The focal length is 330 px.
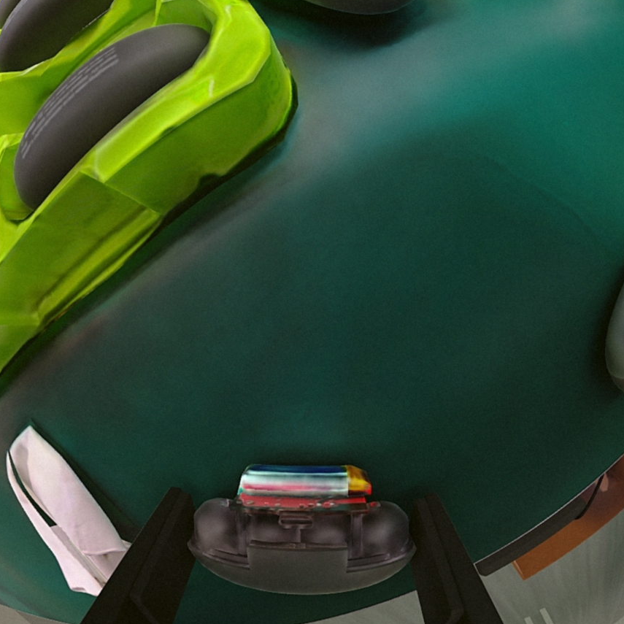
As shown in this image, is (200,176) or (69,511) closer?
(200,176)

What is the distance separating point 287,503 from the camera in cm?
7.6

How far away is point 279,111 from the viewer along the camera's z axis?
0.227ft

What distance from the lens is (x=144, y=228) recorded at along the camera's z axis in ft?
0.260

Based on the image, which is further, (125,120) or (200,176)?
(200,176)

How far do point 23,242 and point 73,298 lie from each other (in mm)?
28

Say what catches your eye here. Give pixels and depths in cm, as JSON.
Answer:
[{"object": "white cloth", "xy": [74, 538], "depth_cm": 9.0}, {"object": "grey lidded case", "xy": [257, 547], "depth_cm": 6.9}, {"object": "grey case shell", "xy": [54, 45], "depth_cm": 5.8}]

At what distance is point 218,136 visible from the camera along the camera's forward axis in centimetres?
6.1

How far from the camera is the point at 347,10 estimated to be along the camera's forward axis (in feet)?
0.208

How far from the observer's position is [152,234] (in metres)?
0.080

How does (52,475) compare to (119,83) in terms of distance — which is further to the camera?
(52,475)

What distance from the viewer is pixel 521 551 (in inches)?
11.17

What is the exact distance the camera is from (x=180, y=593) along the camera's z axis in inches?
2.56

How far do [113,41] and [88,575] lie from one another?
0.221 m

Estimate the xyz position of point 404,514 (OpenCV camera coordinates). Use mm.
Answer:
(26, 58, 79)

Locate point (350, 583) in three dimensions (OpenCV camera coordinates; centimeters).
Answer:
(1.0, 7.3, 6.7)

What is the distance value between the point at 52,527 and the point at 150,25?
0.236 m

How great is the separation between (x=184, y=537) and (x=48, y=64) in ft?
0.517
